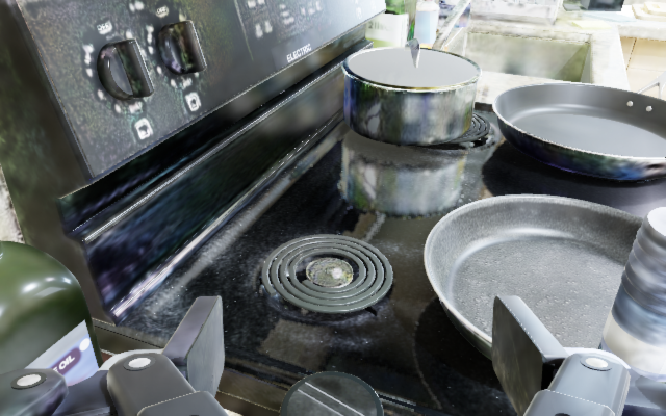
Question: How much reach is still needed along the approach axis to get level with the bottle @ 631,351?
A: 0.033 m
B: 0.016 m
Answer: A

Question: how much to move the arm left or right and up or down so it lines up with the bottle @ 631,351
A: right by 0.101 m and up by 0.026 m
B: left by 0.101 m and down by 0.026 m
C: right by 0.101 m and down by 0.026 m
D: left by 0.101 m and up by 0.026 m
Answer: C

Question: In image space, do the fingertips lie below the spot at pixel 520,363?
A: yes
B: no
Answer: B

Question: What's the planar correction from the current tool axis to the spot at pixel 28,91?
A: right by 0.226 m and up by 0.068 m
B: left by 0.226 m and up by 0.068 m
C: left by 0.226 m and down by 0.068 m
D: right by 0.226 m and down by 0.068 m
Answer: B

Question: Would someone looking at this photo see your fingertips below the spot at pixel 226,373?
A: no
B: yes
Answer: A

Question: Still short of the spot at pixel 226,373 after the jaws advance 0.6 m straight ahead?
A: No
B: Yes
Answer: A

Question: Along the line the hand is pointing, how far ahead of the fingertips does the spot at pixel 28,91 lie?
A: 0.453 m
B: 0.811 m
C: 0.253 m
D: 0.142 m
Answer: C

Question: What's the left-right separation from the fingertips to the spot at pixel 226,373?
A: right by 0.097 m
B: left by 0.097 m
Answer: B

